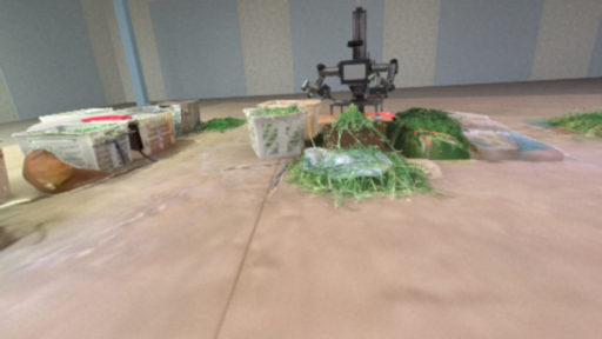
**Question:** From the camera, how far is the white plastic crate at pixel <298, 118>?
**Answer:** Around 2.40 m

**Question:** From the camera, how far is the spot at <515, 139>?
**Answer:** Around 2.14 m

**Question:** From the camera, how far is the clear plastic bag at pixel <340, 160>?
**Answer:** Around 1.97 m

